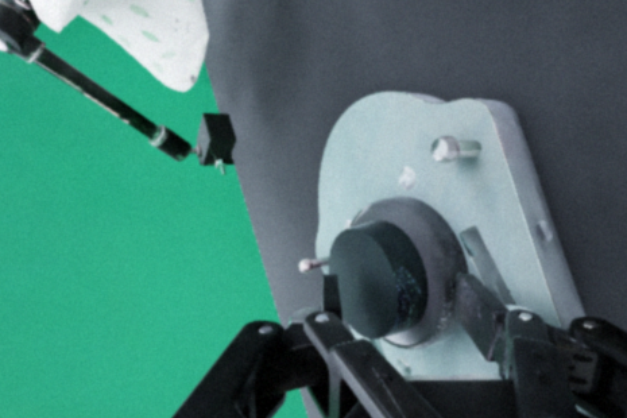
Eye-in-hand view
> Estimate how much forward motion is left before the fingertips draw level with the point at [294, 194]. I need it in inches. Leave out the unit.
8.3
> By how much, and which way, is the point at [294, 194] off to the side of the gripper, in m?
left: 0.067
